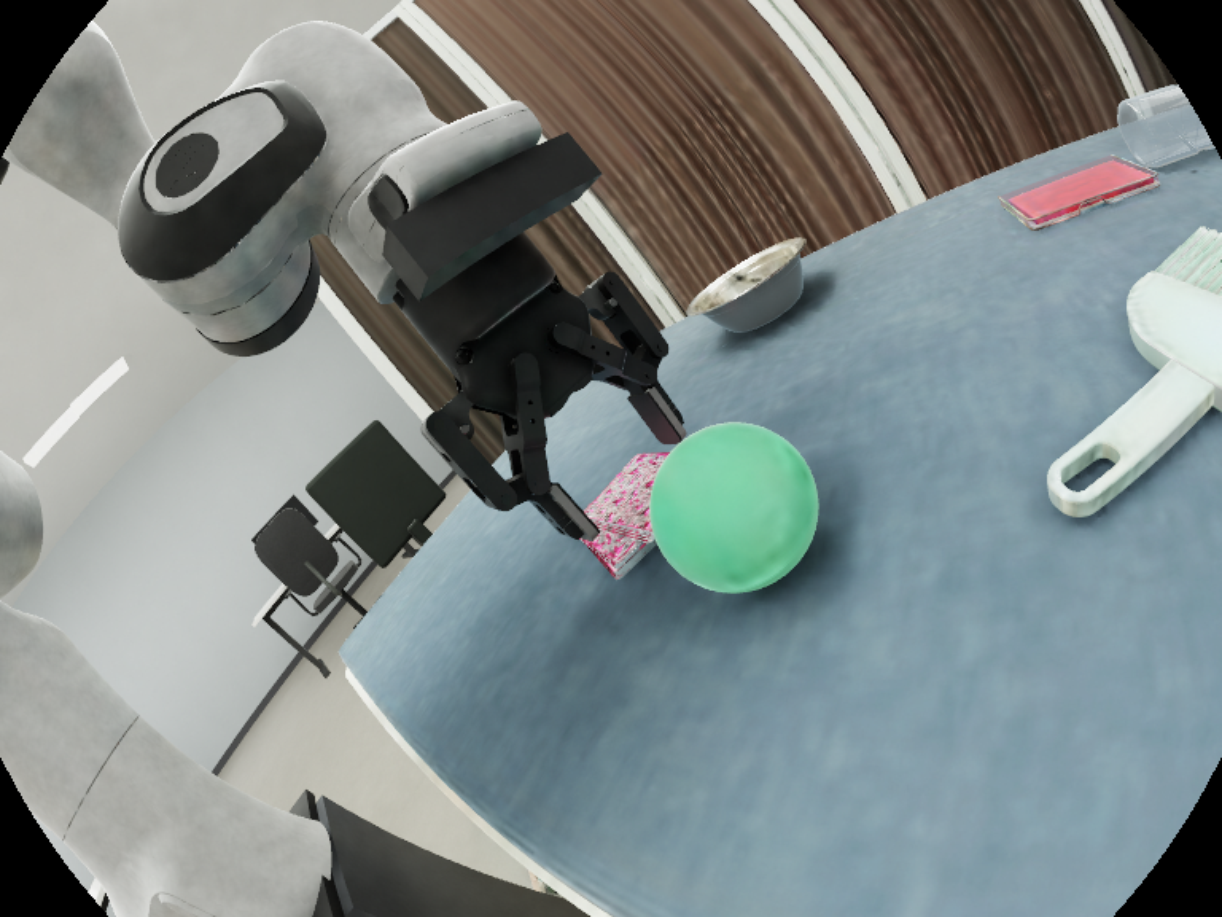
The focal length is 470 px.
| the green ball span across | 0.06 m |
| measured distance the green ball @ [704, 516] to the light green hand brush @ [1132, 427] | 0.15 m |
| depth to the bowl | 0.36 m |
